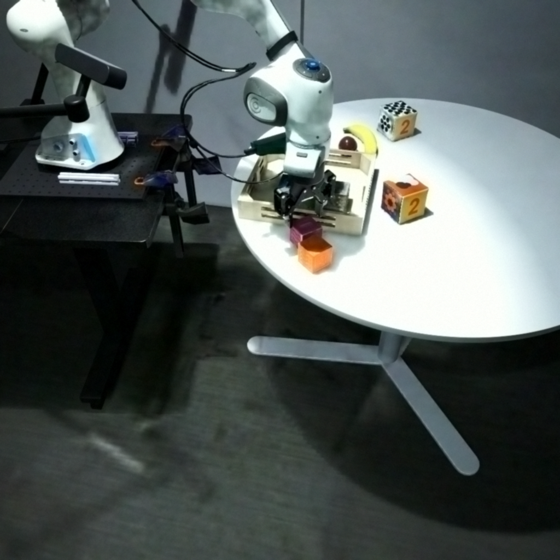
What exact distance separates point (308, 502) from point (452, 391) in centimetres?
62.0

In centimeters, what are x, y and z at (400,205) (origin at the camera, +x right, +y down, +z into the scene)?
(27.7, -17.2, 123.2)

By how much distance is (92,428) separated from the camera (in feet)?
5.57

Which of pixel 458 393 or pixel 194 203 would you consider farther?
pixel 458 393

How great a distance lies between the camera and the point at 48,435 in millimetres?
1682

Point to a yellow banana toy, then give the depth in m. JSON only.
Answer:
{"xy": [361, 130], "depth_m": 1.522}

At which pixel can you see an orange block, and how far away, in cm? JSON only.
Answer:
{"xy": [317, 247], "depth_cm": 113.2}

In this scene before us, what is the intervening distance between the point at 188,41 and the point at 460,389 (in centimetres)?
159.8

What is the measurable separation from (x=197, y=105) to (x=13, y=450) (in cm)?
143.7

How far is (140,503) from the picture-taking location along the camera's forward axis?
60.18 inches

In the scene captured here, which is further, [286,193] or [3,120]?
[3,120]

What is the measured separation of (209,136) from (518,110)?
1215mm

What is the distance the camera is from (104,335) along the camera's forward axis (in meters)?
1.86

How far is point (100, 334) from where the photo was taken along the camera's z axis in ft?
6.47

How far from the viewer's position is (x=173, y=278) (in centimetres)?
217.9

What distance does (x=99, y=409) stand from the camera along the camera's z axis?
173.8cm

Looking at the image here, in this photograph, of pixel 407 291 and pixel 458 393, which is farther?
pixel 458 393

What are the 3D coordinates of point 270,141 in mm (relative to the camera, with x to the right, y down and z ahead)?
(-19, -279, 1078)

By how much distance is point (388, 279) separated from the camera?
1139 millimetres
